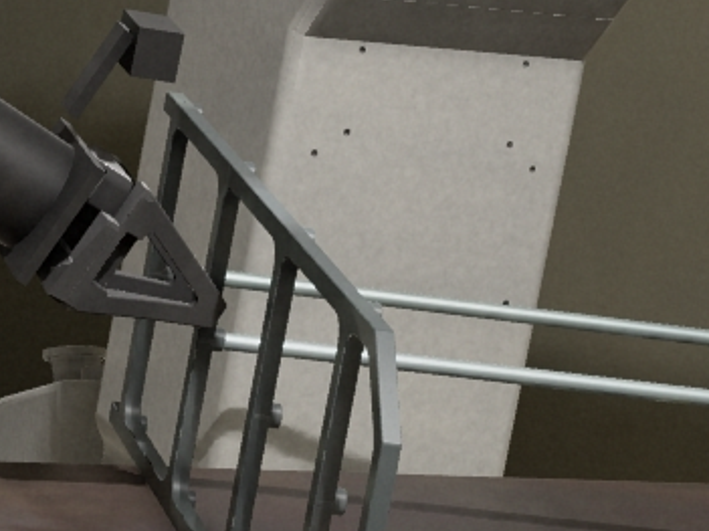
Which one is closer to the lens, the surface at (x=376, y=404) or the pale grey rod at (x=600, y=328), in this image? the surface at (x=376, y=404)
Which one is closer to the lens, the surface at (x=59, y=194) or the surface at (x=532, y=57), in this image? the surface at (x=59, y=194)
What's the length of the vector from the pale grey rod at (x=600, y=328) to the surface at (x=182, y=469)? 0.28 m
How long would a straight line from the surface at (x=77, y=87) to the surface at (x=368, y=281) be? 0.33 m
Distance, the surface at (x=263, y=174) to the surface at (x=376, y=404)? 0.53 m
